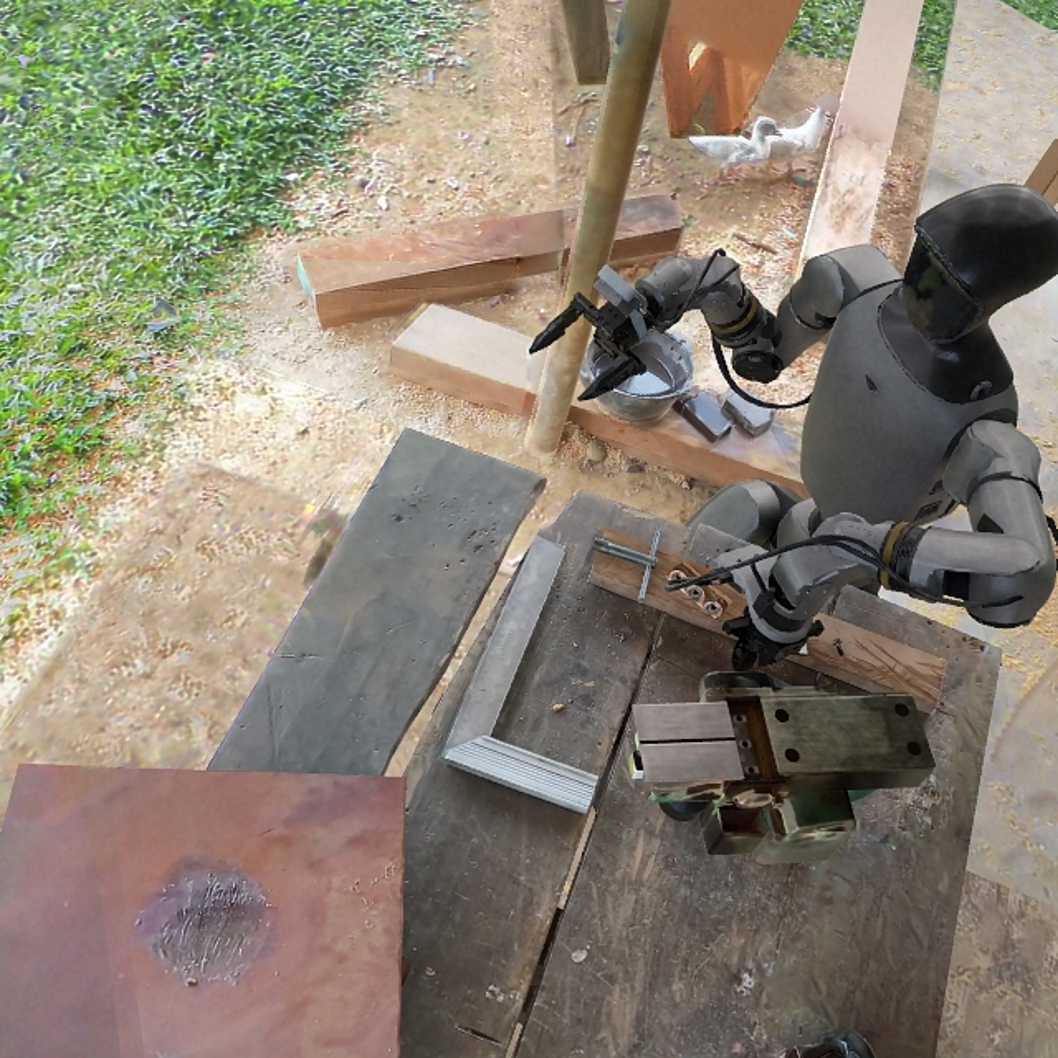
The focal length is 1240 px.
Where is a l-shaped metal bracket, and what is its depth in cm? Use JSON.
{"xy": [485, 757], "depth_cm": 124.4}
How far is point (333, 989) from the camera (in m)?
1.041
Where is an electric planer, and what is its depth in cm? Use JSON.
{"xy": [738, 751], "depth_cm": 113.3}
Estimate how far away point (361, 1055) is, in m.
1.013
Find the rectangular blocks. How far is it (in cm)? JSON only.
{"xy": [706, 425], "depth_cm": 254.7}
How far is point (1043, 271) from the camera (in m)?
1.134
